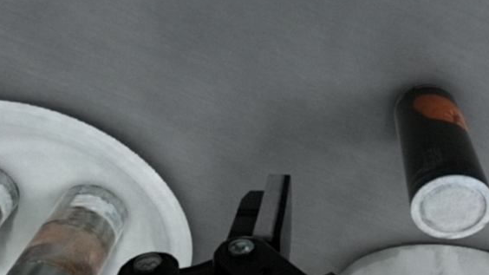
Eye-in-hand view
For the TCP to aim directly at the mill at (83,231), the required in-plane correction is 19.2 centimeters left and 10.7 centimeters down.
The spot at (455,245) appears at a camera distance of 38.0 centimeters.
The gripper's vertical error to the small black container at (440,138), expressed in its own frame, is 2.2 centimeters down.
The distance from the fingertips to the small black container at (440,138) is 10.2 centimeters.
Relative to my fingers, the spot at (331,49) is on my left.
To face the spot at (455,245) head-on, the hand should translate 6.6 centimeters right and 14.4 centimeters down.
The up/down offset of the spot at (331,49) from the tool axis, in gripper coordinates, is 1.4 centimeters up.
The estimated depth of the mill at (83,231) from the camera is 33.2 centimeters.
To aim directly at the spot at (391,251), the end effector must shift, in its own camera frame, down.
